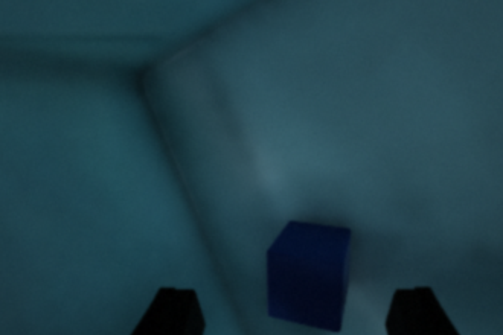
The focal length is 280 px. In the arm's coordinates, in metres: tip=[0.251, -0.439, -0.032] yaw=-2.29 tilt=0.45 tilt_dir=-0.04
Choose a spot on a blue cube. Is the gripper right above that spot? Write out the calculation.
Blue cube: at (317, 255)
Going straight down, the gripper lands at: (302, 271)
Gap right in the image ≈ 0.006 m
Gap up in the image ≈ 0.007 m
Image right, in the arm's axes = (cos(yaw), sin(yaw)) = (cos(-2.29), sin(-2.29)) = (-0.659, -0.752)
Image up, in the arm's axes = (-sin(yaw), cos(yaw)) = (0.752, -0.659)
Move = gap right · image right + gap up · image up = 0.006 · (-0.659, -0.752) + 0.007 · (0.752, -0.659) = (0.001, -0.009) m
Goal = tip + move = (0.251, -0.439) + (0.001, -0.009) = (0.252, -0.448) m
Distance to move = √(0.001² + (-0.009)²) = 0.009 m
Lined up (within 0.02 m)? 0.009 < 0.02, so yes
